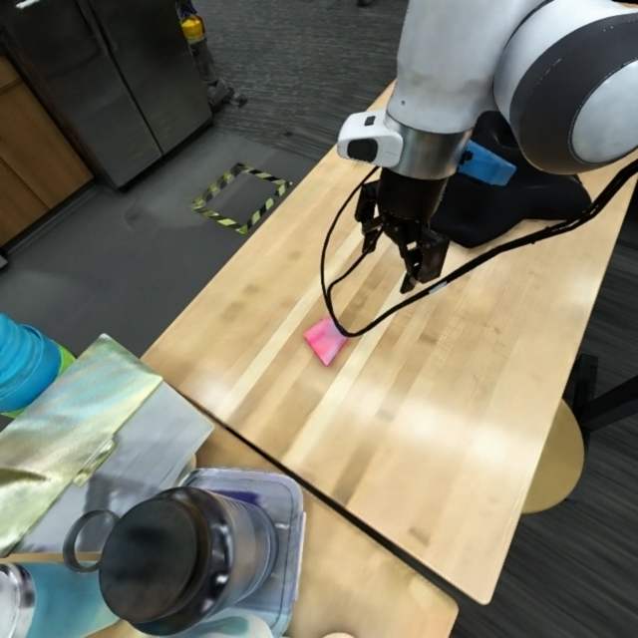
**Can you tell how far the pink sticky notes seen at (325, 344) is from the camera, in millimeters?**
592 mm

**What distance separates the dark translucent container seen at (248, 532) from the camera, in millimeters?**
304 mm

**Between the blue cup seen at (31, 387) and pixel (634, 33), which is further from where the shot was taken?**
the blue cup seen at (31, 387)

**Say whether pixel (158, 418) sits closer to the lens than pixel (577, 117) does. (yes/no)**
no

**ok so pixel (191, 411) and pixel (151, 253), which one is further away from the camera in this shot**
pixel (151, 253)

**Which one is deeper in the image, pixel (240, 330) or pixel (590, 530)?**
pixel (590, 530)

